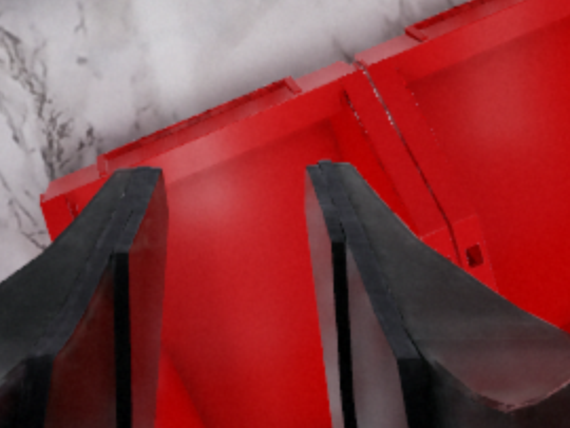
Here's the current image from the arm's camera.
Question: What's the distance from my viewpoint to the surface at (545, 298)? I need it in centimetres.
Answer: 41.0 centimetres

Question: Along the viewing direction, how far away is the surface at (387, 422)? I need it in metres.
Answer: 0.084 metres

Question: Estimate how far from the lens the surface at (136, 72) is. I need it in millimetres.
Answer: 322 millimetres

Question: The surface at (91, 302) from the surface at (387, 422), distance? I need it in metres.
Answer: 0.032 metres

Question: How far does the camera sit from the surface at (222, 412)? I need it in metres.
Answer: 0.395 metres

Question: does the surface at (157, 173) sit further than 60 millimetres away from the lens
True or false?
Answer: true

